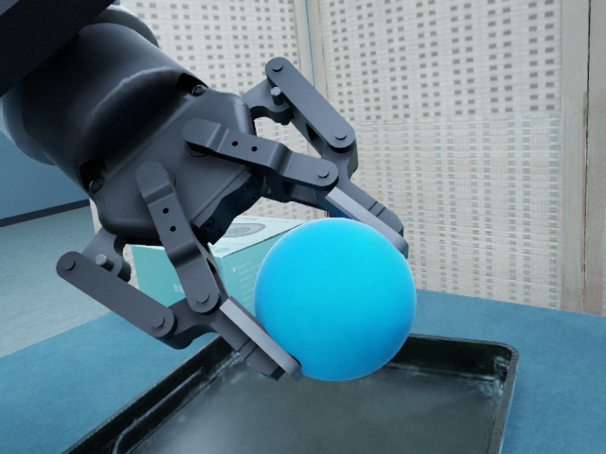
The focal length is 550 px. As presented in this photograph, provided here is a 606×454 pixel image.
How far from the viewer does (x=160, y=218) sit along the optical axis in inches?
8.73

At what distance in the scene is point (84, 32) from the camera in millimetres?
244

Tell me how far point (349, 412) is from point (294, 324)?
292 millimetres

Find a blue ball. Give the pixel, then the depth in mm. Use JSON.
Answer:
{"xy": [348, 321], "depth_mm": 187}

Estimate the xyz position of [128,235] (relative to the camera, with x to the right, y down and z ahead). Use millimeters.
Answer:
(-74, 3, 234)

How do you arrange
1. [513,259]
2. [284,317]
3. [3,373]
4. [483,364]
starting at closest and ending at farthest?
[284,317] → [483,364] → [3,373] → [513,259]

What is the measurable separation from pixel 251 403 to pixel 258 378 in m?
0.043

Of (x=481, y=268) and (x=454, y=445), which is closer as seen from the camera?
(x=454, y=445)

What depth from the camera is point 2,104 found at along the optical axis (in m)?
0.245

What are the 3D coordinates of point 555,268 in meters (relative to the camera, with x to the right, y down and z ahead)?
(0.394, 0.064, 0.864)

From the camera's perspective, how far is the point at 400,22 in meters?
0.938

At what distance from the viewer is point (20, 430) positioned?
486mm

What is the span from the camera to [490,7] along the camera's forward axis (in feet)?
2.727

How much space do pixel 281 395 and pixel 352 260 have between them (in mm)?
332

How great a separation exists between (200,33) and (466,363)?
2.226 feet

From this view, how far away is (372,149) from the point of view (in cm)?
104.2

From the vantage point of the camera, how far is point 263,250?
662 mm

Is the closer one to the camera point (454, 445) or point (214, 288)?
point (214, 288)
